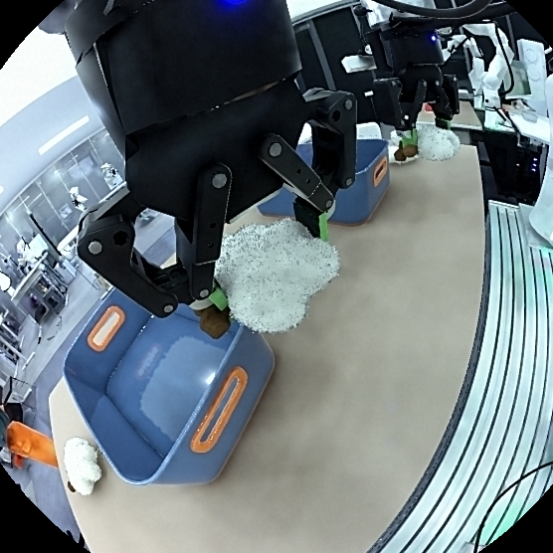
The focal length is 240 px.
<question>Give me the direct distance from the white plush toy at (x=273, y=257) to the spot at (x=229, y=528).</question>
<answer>10.1 inches</answer>
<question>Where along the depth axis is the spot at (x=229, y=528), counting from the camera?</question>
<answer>5.2 inches</answer>
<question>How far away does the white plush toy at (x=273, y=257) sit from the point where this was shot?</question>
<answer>5.1 inches</answer>
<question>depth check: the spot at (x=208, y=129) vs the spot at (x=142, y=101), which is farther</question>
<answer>the spot at (x=208, y=129)</answer>
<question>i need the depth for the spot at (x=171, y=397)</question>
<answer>9.8 inches</answer>
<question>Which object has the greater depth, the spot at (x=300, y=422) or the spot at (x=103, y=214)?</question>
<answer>the spot at (x=300, y=422)</answer>
